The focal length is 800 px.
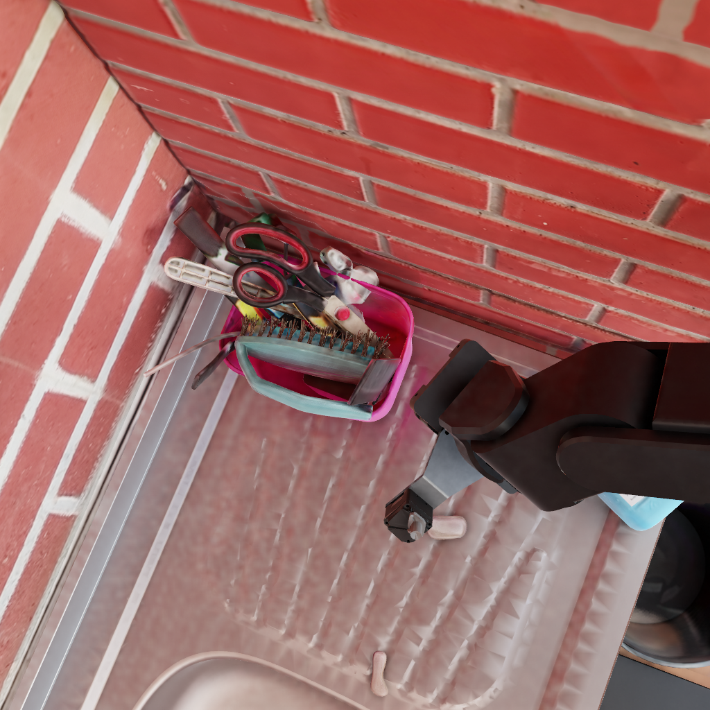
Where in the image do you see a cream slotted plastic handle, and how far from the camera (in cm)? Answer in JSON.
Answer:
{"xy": [206, 280], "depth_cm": 74.5}

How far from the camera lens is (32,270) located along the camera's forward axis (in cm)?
59.4

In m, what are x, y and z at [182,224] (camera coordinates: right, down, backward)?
(-0.161, -0.121, -0.747)

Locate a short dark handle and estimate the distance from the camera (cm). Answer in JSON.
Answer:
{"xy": [224, 352], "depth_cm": 74.5}

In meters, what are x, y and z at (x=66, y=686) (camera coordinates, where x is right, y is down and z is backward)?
(-0.298, 0.343, -0.832)

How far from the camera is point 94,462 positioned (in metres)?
0.80

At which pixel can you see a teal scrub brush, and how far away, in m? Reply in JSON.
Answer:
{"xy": [283, 347], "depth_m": 0.742}

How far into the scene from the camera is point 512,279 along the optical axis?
0.70 metres

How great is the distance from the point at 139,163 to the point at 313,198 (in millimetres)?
149

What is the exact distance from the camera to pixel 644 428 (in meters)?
0.41

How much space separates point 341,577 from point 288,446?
0.481 feet

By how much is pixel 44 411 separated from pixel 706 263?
1.719 feet

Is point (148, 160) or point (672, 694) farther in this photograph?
point (672, 694)

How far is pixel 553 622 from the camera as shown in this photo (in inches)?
31.07

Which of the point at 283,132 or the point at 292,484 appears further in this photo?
the point at 292,484

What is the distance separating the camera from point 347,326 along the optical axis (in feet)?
2.51

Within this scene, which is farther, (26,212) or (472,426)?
(26,212)

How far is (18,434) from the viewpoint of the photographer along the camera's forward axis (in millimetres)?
651

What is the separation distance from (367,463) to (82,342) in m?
0.32

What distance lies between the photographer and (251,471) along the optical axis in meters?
0.86
